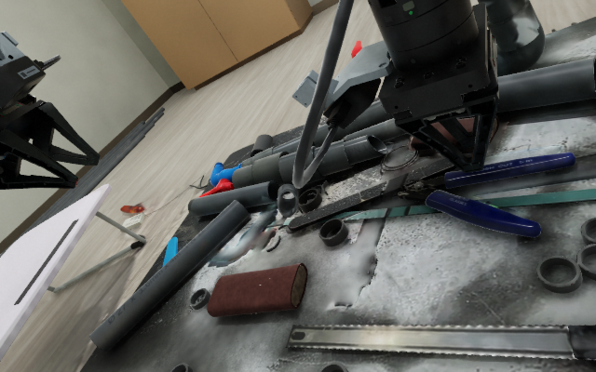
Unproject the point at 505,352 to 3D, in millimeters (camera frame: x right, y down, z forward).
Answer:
(113, 91, 205)

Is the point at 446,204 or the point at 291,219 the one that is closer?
the point at 446,204

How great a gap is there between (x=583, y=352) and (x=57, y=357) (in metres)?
1.18

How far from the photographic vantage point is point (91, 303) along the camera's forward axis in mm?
1137

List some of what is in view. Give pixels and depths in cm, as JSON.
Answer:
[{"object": "green saw blade", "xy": [527, 199], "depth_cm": 27.5}, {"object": "blue handled cutters", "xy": [463, 213], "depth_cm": 28.3}, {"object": "dark gray file", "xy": [365, 197], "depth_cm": 37.0}, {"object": "hacksaw blade", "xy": [540, 339], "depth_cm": 20.1}, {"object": "long gray pipe", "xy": [120, 325], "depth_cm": 40.5}, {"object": "white folding table", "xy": [29, 255], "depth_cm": 99.5}]

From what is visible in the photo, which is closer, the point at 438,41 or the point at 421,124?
the point at 438,41

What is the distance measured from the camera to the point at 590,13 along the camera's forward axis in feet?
3.04

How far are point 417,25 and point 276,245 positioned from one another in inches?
9.83

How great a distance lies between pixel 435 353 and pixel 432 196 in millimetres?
130

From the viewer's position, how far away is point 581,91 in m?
0.31

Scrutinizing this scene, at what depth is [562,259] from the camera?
0.22 metres

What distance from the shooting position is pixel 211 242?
0.45 m

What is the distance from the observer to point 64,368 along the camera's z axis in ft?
3.08

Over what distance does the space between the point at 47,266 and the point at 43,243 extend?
0.22m

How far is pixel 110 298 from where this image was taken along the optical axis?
110.1 cm

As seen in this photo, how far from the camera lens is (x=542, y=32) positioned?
0.37 m

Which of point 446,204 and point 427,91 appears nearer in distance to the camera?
point 427,91

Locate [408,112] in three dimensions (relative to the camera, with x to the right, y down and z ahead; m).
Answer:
(0.076, -0.050, 0.260)
